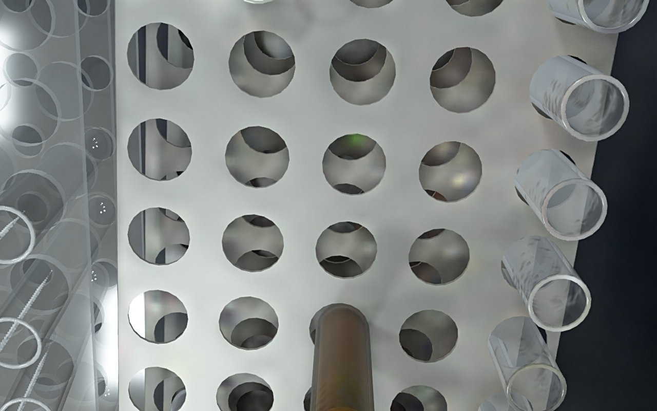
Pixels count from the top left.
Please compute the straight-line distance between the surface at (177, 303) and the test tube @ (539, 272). approx. 3.6 inches
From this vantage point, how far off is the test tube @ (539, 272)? approx. 5.8 inches
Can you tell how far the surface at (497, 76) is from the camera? approx. 5.9 inches
